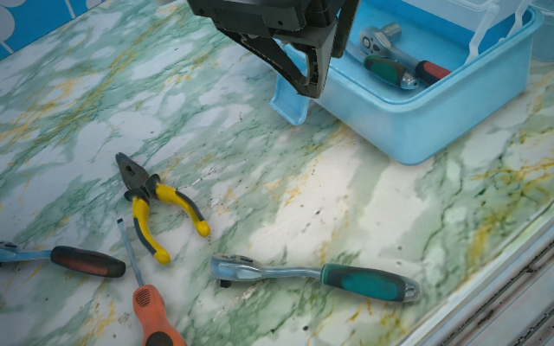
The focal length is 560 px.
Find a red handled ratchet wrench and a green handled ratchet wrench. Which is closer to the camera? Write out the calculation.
Red handled ratchet wrench: pixel (99, 268), depth ≈ 44.7 cm
Green handled ratchet wrench: pixel (333, 274), depth ≈ 37.9 cm
Comparison: 37.9 < 44.7
Answer: green handled ratchet wrench
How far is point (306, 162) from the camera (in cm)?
49.4
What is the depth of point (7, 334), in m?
0.449
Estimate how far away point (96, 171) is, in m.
0.566
